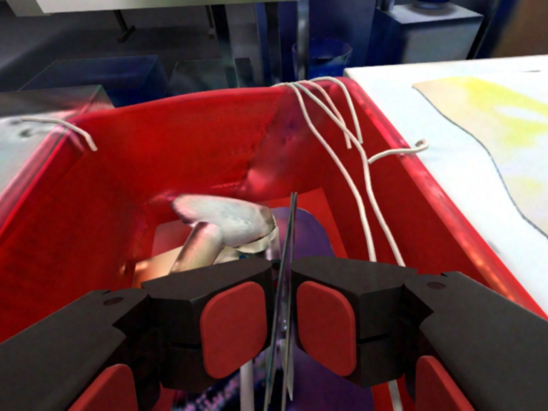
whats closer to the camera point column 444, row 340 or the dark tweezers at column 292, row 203 point column 444, row 340
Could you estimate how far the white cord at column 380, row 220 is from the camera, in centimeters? 18.4 centimeters
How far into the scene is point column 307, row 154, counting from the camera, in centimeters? 33.9 centimeters
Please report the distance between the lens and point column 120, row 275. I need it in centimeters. 26.9 centimeters
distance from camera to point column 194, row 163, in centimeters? 32.0 centimeters
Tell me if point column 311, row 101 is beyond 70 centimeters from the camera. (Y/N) N
